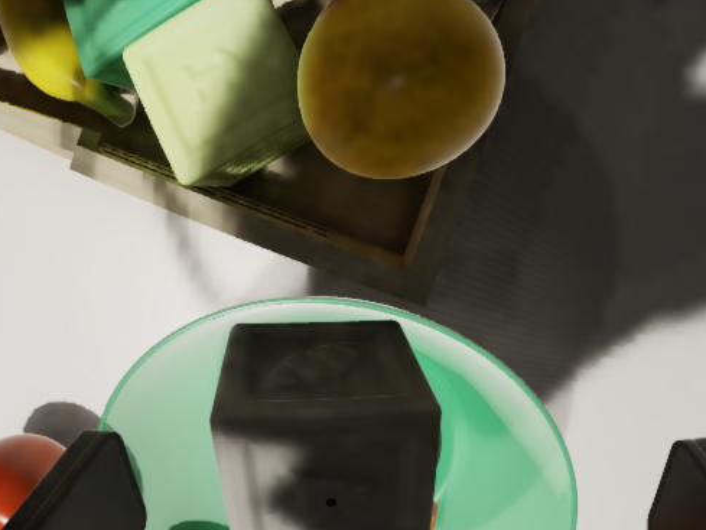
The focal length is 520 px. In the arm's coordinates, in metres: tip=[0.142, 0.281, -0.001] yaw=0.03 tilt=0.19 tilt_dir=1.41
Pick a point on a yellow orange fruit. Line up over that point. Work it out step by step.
Yellow orange fruit: pixel (380, 52)
Going straight down, the gripper lands at: (393, 365)
Offset right in the picture ≈ -0.003 m
Offset up in the picture ≈ 0.077 m
Picture right, in the arm's axes = (cos(yaw), sin(yaw)) = (cos(0.03), sin(0.03)) = (1.000, 0.030)
Picture up, in the arm's axes = (-sin(yaw), cos(yaw)) = (-0.030, 1.000)
Move = offset right · picture right + offset up · picture up = -0.003 · (1.000, 0.030) + 0.077 · (-0.030, 1.000) = (-0.005, 0.077) m
Target = tip + move = (0.142, 0.281) + (-0.005, 0.077) = (0.137, 0.358) m
Distance to move = √((-0.005)² + 0.077²) = 0.077 m
Lined up before moving (within 0.02 m)? 0.077 ≥ 0.02, so no
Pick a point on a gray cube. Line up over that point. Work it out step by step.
Gray cube: pixel (357, 490)
Going straight down, the gripper lands at: (393, 365)
Offset right in the picture ≈ -0.009 m
Offset up in the picture ≈ -0.027 m
Picture right, in the arm's axes = (cos(yaw), sin(yaw)) = (cos(0.03), sin(0.03)) = (1.000, 0.030)
Picture up, in the arm's axes = (-sin(yaw), cos(yaw)) = (-0.030, 1.000)
Move = offset right · picture right + offset up · picture up = -0.009 · (1.000, 0.030) + (-0.027) · (-0.030, 1.000) = (-0.008, -0.027) m
Target = tip + move = (0.142, 0.281) + (-0.008, -0.027) = (0.134, 0.254) m
Distance to move = √((-0.008)² + (-0.027)²) = 0.028 m
Lined up before moving (within 0.02 m)? 0.028 ≥ 0.02, so no
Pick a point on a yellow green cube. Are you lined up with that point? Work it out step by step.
Yellow green cube: pixel (243, 119)
Going straight down, the gripper lands at: (393, 365)
Offset right in the picture ≈ -0.046 m
Offset up in the picture ≈ 0.068 m
Picture right, in the arm's axes = (cos(yaw), sin(yaw)) = (cos(0.03), sin(0.03)) = (1.000, 0.030)
Picture up, in the arm's axes = (-sin(yaw), cos(yaw)) = (-0.030, 1.000)
Move = offset right · picture right + offset up · picture up = -0.046 · (1.000, 0.030) + 0.068 · (-0.030, 1.000) = (-0.048, 0.067) m
Target = tip + move = (0.142, 0.281) + (-0.048, 0.067) = (0.094, 0.348) m
Distance to move = √((-0.048)² + 0.067²) = 0.082 m
Lined up (within 0.02 m)? 0.082 ≥ 0.02, so no
